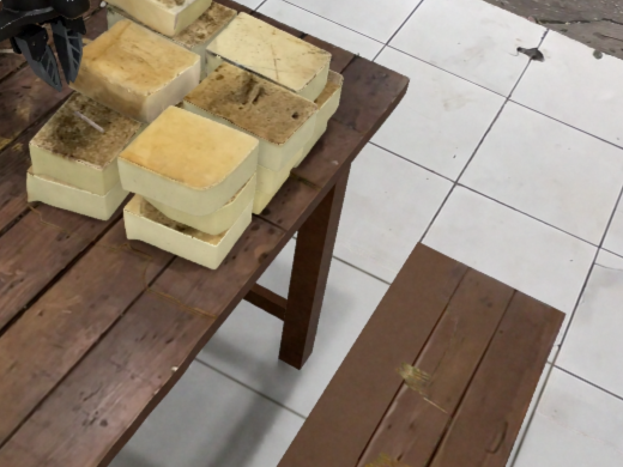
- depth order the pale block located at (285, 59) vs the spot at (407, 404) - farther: spot at (407, 404)
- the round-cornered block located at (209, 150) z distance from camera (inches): 39
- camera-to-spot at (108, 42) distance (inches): 43
